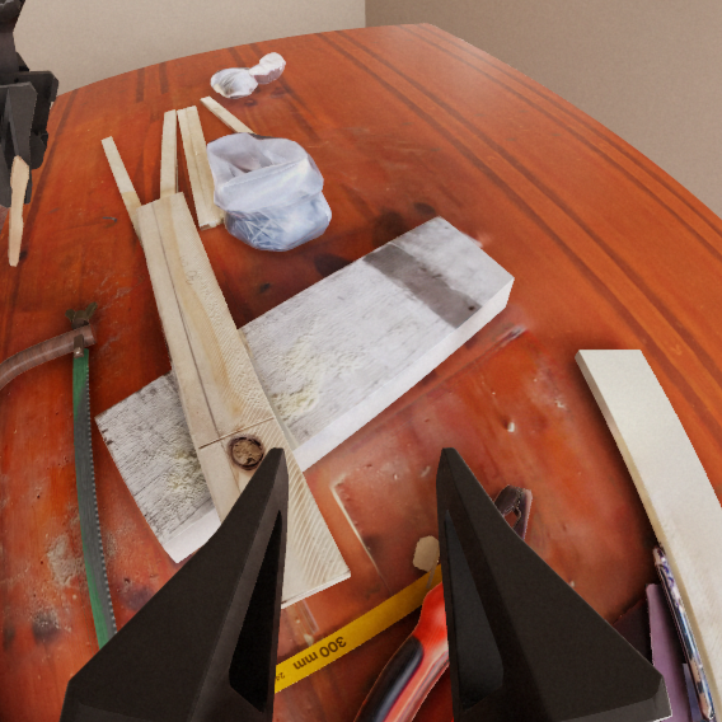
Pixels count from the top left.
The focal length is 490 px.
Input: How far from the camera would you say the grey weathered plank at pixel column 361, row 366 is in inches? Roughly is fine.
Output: 11
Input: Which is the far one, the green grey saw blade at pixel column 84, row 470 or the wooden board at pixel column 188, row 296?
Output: wooden board
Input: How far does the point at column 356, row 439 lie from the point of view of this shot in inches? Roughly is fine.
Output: 12
